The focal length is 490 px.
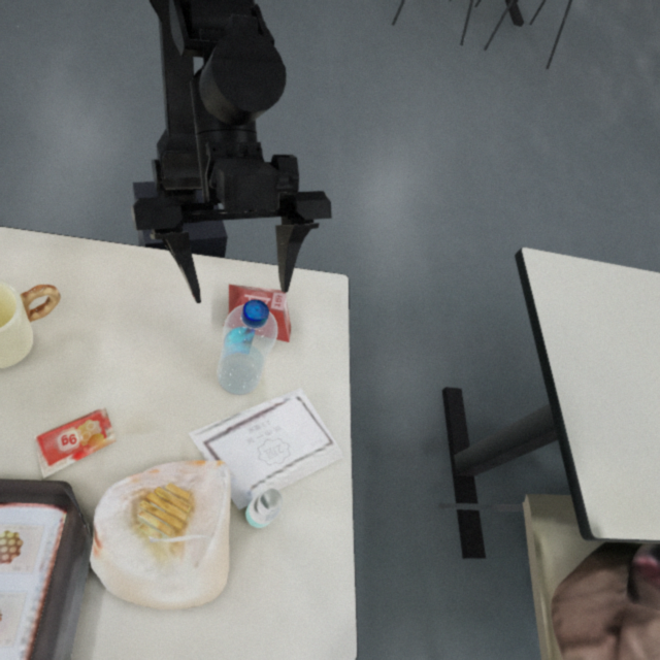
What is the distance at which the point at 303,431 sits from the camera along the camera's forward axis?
730 millimetres

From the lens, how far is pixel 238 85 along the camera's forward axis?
36.3 centimetres

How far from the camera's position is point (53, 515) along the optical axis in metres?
0.59

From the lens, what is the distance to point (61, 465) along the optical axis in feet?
2.03

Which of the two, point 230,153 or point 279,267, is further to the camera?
point 279,267

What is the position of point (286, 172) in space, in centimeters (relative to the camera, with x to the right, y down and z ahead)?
(-3.7, -13.3, 41.2)

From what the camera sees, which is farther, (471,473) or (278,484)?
(471,473)

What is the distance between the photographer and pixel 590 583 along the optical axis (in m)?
0.97

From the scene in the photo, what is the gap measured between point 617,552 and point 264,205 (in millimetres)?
1063

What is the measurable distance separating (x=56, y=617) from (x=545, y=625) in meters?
0.91

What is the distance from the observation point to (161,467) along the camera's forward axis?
2.072 feet

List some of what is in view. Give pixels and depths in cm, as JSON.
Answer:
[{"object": "dark tray", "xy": [74, 571], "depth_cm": 56.0}, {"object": "small red packet", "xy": [55, 442], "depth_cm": 62.7}, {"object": "clear water bottle", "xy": [241, 375], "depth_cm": 66.8}, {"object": "paper bag", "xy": [162, 568], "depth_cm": 57.8}, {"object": "small bottle", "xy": [261, 521], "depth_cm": 60.3}, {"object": "white rectangular paper", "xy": [281, 431], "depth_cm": 72.0}]

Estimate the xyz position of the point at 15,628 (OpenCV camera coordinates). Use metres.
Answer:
(-0.344, 0.327, 0.532)

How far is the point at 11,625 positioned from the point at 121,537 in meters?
0.14

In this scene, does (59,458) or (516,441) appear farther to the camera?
(516,441)

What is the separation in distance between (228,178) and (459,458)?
135.2cm

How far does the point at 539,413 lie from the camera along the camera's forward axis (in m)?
1.19

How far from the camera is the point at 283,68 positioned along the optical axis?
0.37 meters
